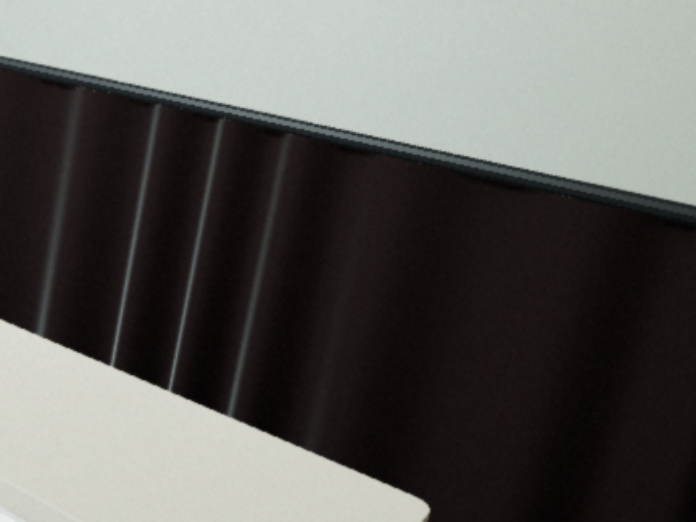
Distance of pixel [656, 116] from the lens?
147.9 centimeters
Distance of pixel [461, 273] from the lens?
111.7 centimeters
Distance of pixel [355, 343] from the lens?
113.1 centimeters
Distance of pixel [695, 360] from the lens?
100.9 centimeters
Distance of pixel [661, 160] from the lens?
148.4 centimeters
